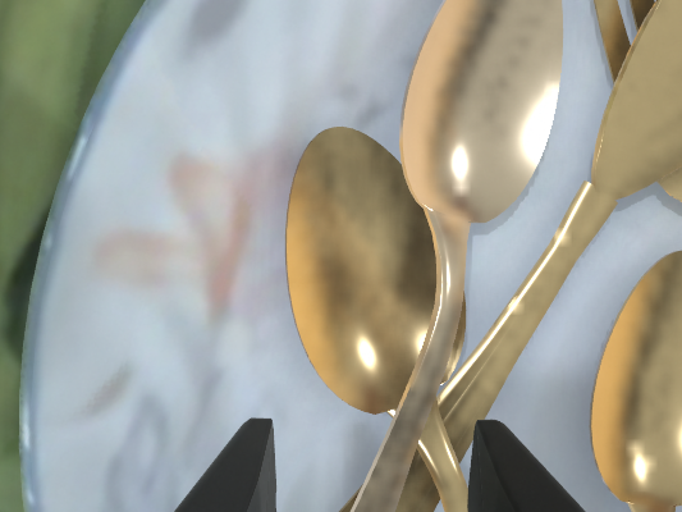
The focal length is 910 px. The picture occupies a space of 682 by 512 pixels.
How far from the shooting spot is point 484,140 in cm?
17.7

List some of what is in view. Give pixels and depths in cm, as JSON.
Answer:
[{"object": "rose gold spoon", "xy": [476, 136], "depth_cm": 17.7}, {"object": "gold butter knife", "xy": [658, 58], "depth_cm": 17.4}]

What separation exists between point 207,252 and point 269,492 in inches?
2.60

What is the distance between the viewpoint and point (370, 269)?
0.577 feet

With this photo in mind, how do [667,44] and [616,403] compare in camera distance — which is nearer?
[667,44]

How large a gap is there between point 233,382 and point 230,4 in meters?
0.07

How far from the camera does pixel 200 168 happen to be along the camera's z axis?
15.6 cm

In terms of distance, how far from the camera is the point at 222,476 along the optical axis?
0.09 metres

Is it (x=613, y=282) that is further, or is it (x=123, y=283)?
(x=613, y=282)

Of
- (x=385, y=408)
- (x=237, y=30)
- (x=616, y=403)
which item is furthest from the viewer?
(x=616, y=403)

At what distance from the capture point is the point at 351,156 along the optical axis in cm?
16.6

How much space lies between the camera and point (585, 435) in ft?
0.65

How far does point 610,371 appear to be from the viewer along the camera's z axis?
19.1 centimetres

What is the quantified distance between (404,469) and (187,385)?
0.141 feet

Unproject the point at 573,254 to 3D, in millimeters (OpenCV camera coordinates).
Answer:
(45, 0, 177)

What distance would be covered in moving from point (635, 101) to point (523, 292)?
0.04 meters

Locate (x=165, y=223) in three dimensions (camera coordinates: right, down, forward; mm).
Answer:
(-30, -6, 155)

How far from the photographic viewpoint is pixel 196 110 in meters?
0.15
